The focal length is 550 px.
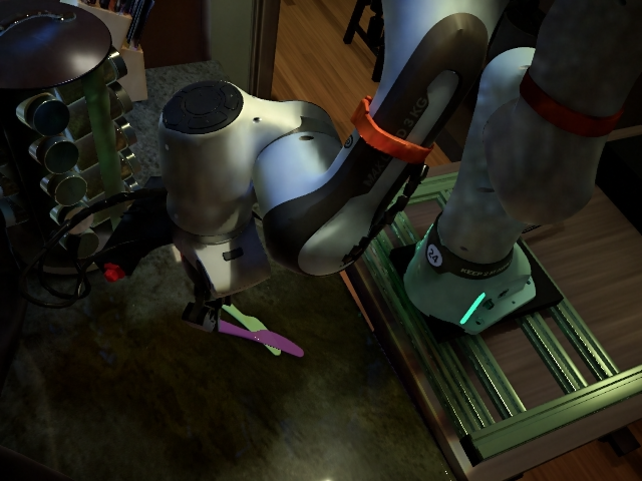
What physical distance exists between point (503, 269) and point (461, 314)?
0.318 feet

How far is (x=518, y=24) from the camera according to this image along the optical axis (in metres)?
2.227

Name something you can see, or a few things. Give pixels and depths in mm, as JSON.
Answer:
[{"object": "purple plastic knife", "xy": [257, 336], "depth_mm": 813}, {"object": "spice jar", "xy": [38, 116], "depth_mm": 607}]

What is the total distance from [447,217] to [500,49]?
5.304 ft

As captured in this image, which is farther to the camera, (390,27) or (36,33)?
(36,33)

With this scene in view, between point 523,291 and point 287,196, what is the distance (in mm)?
594

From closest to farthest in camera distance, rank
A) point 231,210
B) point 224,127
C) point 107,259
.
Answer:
point 224,127 → point 231,210 → point 107,259

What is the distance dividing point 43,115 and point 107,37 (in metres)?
0.129

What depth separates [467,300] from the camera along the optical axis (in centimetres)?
82.9

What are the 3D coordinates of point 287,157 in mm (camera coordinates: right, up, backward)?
(-30, 74, -493)

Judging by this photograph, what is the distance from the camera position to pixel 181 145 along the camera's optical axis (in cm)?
46.5

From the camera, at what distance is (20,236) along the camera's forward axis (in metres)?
0.838

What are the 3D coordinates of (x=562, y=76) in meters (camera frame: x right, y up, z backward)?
(0.238, 0.162, -0.547)

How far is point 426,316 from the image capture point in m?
0.885

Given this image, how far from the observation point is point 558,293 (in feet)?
3.090

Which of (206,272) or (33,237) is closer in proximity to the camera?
(206,272)

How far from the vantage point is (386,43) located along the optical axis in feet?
1.351

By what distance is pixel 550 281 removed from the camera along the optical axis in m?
0.956
